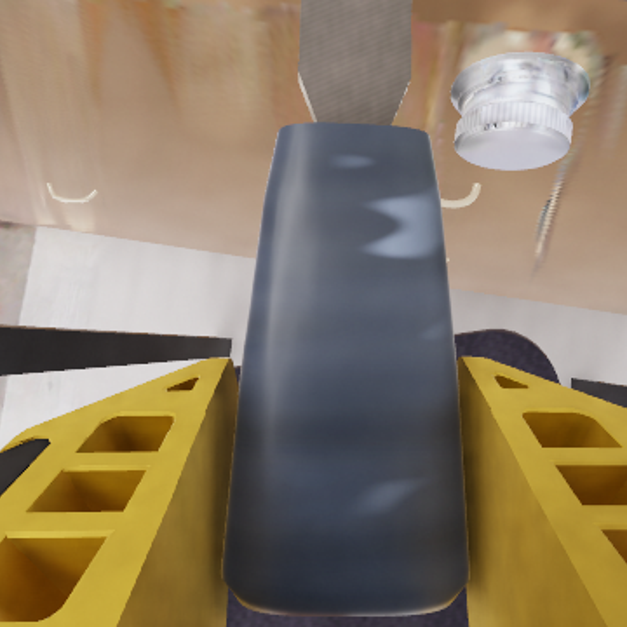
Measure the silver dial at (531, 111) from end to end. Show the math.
Actual size ≈ 5.9 cm
Endpoints: (460, 111), (572, 111)
Size in the image = 572 - 460 = 112 px
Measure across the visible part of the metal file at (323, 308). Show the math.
Actual size ≈ 3.4 cm
Endpoints: (249, 308), (450, 308)
Size in the image = 450 - 249 = 201 px
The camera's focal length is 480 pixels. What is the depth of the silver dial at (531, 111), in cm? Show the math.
Depth = focal length × actual size / size in the image = 480 × 5.9 / 112 = 25.3 cm
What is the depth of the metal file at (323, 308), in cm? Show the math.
Depth = focal length × actual size / size in the image = 480 × 3.4 / 201 = 8.1 cm
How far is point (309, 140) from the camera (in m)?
0.082
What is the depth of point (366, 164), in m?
0.082
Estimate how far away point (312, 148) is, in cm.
8.2
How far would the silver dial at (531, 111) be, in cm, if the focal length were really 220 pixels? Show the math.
Depth = focal length × actual size / size in the image = 220 × 5.9 / 112 = 11.6 cm
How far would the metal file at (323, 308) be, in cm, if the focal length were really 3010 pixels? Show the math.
Depth = focal length × actual size / size in the image = 3010 × 3.4 / 201 = 50.9 cm
